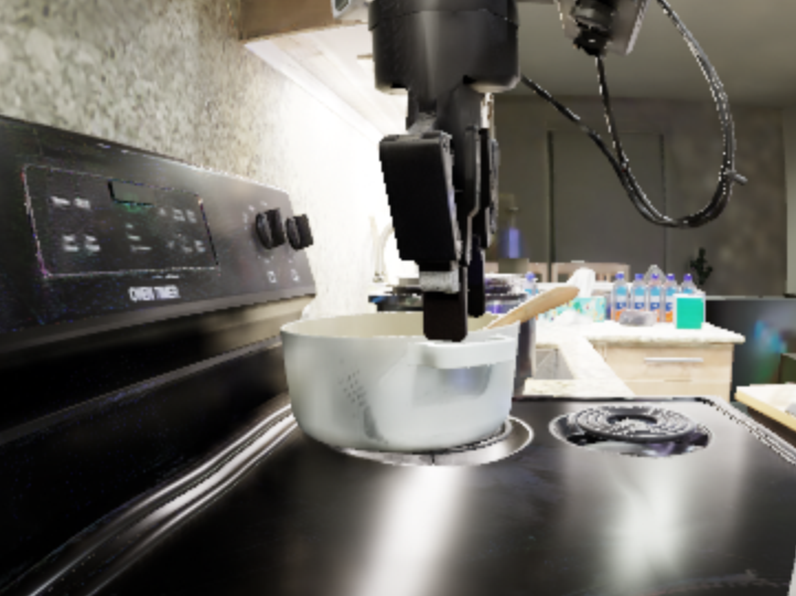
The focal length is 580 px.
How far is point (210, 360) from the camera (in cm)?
55.4
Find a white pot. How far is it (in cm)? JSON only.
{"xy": [402, 380], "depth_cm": 48.2}
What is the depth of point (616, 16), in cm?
22.0
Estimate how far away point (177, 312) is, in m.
0.44
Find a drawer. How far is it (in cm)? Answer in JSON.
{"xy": [642, 367], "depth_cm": 179.0}
